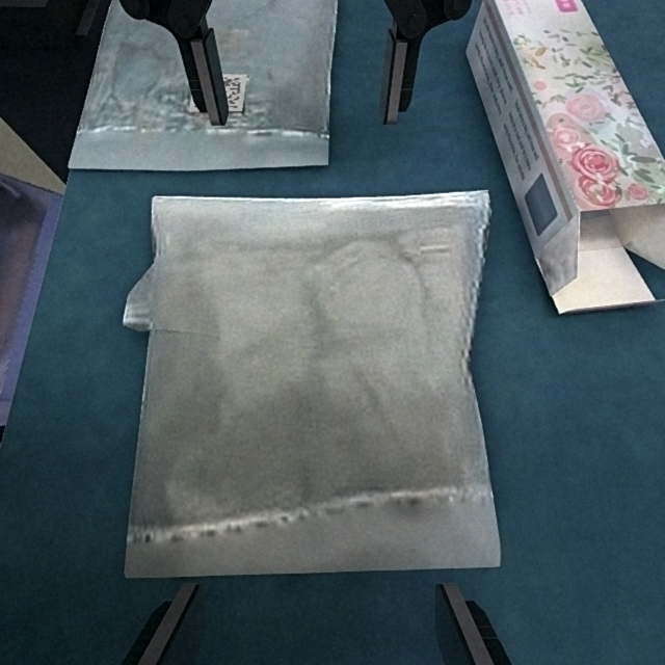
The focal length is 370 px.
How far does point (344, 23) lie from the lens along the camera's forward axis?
0.984ft

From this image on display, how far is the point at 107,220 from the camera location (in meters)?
0.237

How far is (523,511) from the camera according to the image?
0.181m

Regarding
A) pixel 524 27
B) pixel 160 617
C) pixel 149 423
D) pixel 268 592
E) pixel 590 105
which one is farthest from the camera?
pixel 524 27

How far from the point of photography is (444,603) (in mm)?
125

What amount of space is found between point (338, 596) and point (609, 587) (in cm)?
12.6

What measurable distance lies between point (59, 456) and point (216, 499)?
89 millimetres

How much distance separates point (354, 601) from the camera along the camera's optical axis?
0.554 ft

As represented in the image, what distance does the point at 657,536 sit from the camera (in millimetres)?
178

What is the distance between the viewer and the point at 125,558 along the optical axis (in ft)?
0.572

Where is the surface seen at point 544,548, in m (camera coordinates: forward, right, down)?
(0.176, 0.102, 0.104)

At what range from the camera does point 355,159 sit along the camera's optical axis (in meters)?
0.253

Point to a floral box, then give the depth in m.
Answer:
[566,118], 0.207 m

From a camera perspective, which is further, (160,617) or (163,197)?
(163,197)

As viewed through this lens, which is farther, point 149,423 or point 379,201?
point 379,201

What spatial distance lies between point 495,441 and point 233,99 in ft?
0.902

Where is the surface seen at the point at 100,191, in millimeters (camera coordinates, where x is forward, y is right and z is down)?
(244, -155, -94)

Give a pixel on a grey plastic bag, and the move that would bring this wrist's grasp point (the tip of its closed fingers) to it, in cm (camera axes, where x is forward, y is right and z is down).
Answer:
(358, 371), offset (4.4, 1.8, -8.1)

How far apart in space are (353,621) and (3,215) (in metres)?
0.477
